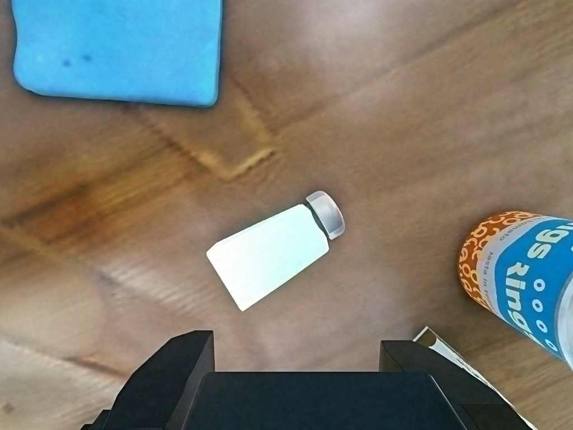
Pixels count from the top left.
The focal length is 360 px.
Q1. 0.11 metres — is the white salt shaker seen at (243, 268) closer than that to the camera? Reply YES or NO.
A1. NO

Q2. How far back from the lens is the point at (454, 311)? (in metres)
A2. Depth: 0.222 metres.

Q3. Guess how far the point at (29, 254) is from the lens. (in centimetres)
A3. I'd say 21.9 centimetres.

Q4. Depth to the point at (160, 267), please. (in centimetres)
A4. About 22.0 centimetres from the camera.

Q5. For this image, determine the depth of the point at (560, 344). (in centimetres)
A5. It's about 13.6 centimetres away.

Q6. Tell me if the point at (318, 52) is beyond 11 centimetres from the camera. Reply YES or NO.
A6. YES

